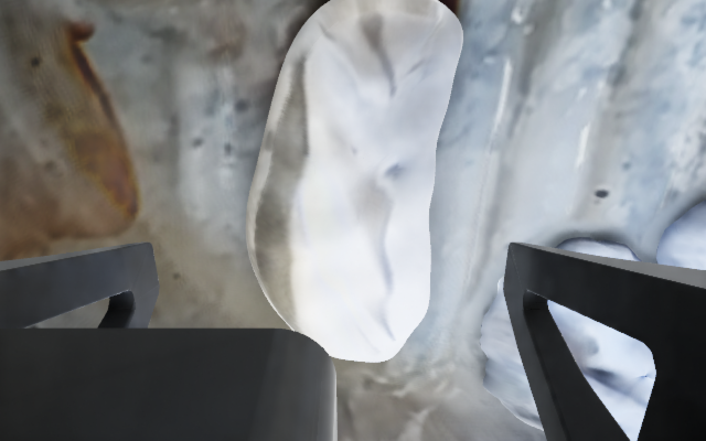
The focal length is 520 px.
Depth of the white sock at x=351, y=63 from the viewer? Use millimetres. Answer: 136 mm or so.
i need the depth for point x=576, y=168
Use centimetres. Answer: It's 16.8 cm away.
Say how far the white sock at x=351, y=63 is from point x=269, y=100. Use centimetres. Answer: About 3.6 cm, straight-line.
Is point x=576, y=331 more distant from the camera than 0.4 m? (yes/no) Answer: No.
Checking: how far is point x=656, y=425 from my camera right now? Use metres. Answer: About 0.071 m from the camera.
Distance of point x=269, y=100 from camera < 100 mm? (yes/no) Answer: No.
